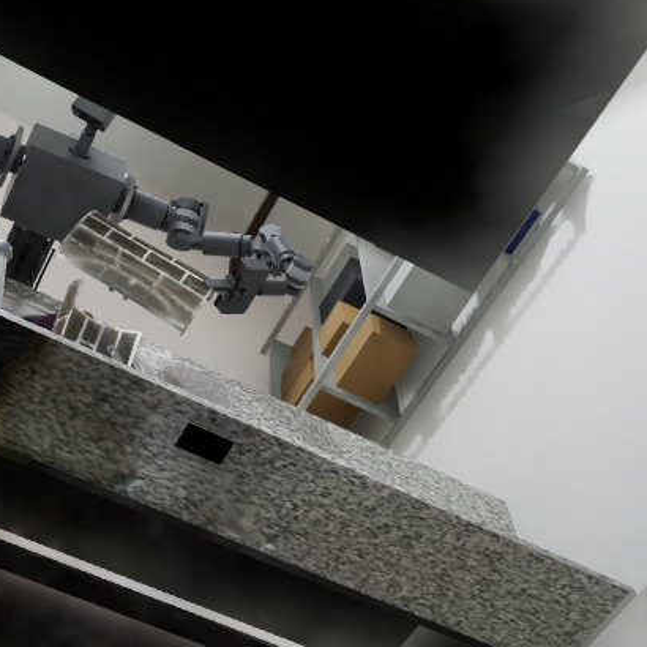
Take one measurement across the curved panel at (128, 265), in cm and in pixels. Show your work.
Physical size ≈ 37.4 cm
Endpoints: (71, 230), (199, 309)
Size in the image = √((199 - 71)² + (309 - 230)²) = 150 px
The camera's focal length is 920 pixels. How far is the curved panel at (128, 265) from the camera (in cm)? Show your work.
Depth = focal length × physical size / size in the image = 920 × 37.4 / 150 = 229.4 cm
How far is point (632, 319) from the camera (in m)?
2.738
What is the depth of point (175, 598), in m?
3.135
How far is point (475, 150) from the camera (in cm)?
172.2
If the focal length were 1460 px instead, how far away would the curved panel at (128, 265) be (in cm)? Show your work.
Depth = focal length × physical size / size in the image = 1460 × 37.4 / 150 = 364.0 cm
